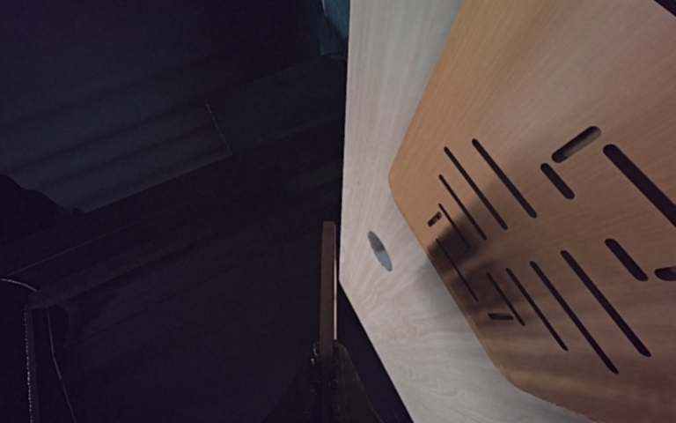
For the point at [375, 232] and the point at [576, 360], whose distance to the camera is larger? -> the point at [375, 232]
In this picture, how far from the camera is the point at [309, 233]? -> 1.75 m
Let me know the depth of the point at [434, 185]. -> 0.14 m
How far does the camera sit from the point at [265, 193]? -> 1.73 m
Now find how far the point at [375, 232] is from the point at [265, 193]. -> 1.52 m
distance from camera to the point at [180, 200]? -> 1.55 m
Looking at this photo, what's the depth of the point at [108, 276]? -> 1.55 m
